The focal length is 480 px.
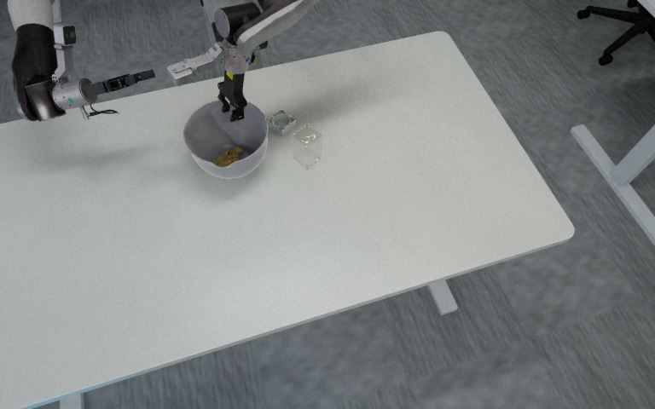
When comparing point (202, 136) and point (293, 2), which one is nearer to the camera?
point (293, 2)

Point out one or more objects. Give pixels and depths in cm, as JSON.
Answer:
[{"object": "grey mixing bowl", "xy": [219, 132], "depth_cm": 128.2}]

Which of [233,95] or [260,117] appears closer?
[233,95]

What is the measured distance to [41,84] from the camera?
1.073m

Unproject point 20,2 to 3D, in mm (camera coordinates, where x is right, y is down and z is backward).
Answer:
(-724, -475, -1120)

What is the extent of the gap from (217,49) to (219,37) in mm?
438

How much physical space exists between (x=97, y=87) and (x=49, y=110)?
0.474 feet

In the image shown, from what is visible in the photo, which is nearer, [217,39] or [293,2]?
[293,2]

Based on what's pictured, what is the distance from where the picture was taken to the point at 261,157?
118.6 centimetres

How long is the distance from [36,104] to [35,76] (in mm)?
72

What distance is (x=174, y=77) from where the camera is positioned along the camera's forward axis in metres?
0.974

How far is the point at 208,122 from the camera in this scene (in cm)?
124.9

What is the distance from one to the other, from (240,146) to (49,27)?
1.749ft

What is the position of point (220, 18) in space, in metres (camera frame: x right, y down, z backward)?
(-0.217, -0.378, -0.964)

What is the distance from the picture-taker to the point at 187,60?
100.0 cm

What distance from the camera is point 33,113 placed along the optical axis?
43.33 inches

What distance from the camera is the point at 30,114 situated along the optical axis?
1.092m

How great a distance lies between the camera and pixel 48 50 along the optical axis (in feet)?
3.679
